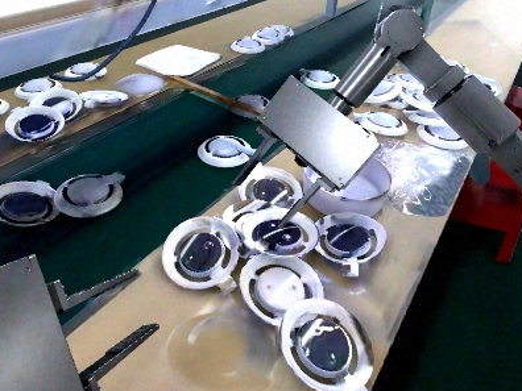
Question: Edge to edge, how wide is the round fixture near x=314, y=348?
Answer: Roughly 5.3 inches.

